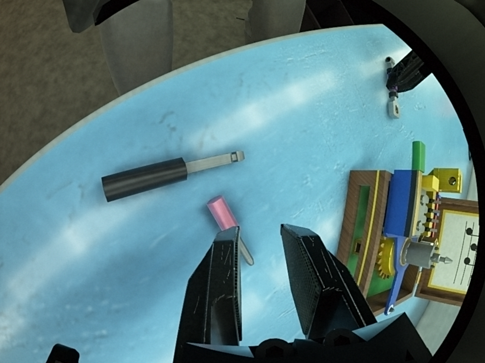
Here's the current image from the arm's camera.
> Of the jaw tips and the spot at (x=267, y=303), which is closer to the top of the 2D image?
the jaw tips
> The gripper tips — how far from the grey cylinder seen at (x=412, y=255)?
18.9 cm
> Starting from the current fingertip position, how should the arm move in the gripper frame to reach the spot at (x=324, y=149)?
6.9 cm to the right, 1.4 cm up, 10.3 cm forward
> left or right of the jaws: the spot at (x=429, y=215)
right
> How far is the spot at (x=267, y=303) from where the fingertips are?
10.6 cm
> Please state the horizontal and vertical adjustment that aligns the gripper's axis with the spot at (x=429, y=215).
18.4 cm to the right, 4.0 cm down
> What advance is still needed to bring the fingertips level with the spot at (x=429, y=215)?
6.0 cm
